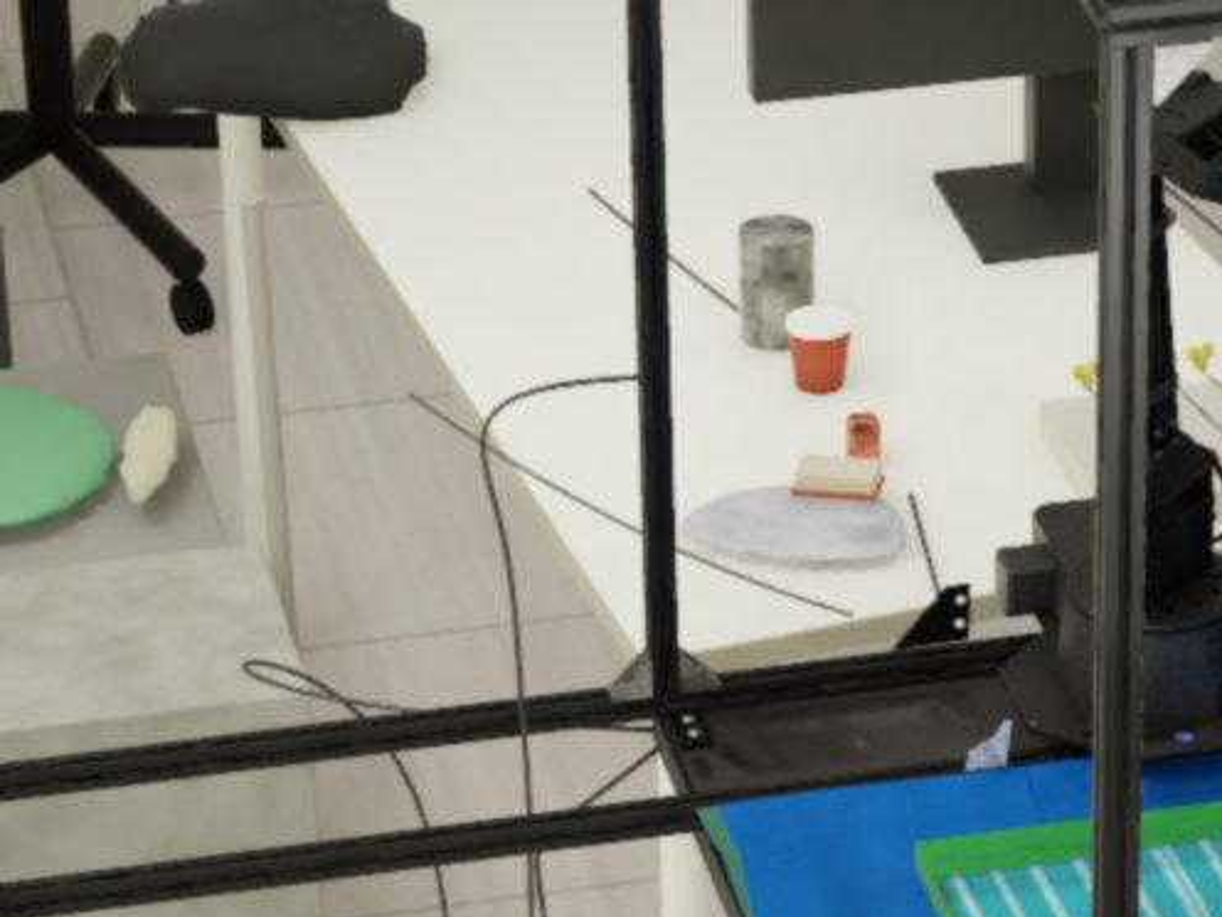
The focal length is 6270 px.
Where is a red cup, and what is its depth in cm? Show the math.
Pixel: (826, 363)
Edge pixels: (819, 305), (819, 393)
Span in the image = 393 − 305 = 88 px
Actual span ≈ 6.9 cm
Distance from the camera = focal length × actual span ÷ span in the image = 6270 × 6.9 ÷ 88 = 491.6 cm
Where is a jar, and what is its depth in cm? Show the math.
Pixel: (789, 247)
Edge pixels: (776, 215), (776, 352)
Span in the image = 352 − 215 = 137 px
Actual span ≈ 10.8 cm
Distance from the camera = focal length × actual span ÷ span in the image = 6270 × 10.8 ÷ 137 = 494.3 cm
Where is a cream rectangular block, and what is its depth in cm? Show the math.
Pixel: (863, 479)
Edge pixels: (793, 474), (884, 480)
Span in the image = √((884 − 793)² + (480 − 474)²) = 91 px
Actual span ≈ 6.8 cm
Distance from the camera = focal length × actual span ÷ span in the image = 6270 × 6.8 ÷ 91 = 468.5 cm
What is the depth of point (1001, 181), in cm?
516.8
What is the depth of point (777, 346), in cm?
491.2
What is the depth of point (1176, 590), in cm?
428.4
